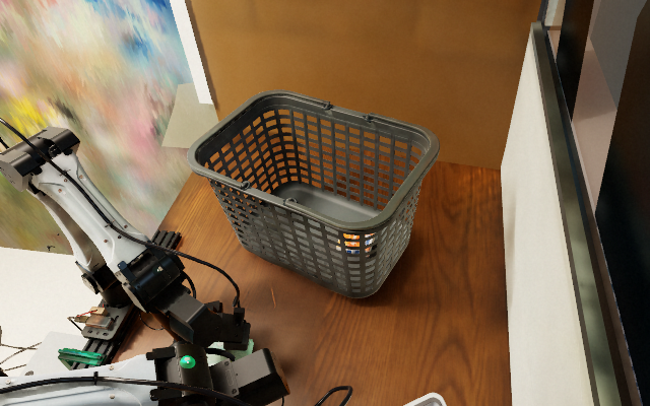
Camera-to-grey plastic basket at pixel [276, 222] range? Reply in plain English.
906 millimetres or so.
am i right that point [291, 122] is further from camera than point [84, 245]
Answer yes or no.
Yes
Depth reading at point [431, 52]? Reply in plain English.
Depth: 1097 millimetres.
